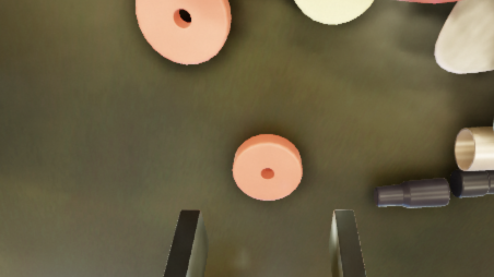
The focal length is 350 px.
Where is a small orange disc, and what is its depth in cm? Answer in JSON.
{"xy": [257, 161], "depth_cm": 18.3}
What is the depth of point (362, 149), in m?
0.192
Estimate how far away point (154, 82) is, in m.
0.169
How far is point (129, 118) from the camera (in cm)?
18.0
